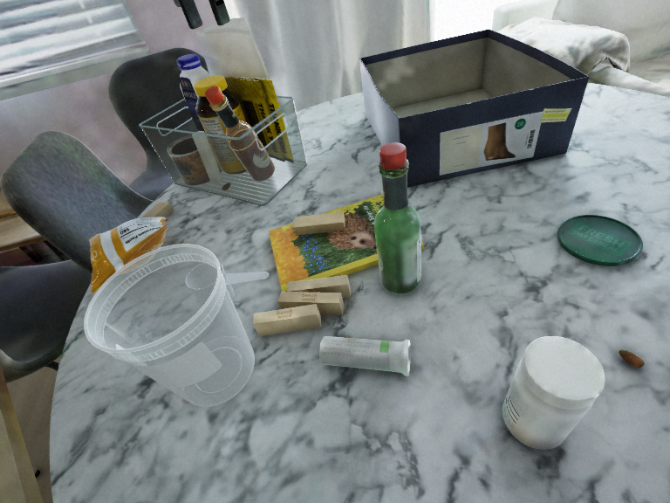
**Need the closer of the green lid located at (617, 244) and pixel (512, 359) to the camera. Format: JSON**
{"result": "pixel (512, 359)"}

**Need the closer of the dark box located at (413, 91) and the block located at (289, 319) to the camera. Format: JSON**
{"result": "block"}

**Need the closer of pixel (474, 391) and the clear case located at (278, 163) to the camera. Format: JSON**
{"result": "pixel (474, 391)"}

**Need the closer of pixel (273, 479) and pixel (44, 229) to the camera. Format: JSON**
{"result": "pixel (273, 479)"}

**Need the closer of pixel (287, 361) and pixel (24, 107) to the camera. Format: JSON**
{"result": "pixel (287, 361)"}

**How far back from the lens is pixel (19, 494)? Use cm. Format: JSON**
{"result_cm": 35.9}

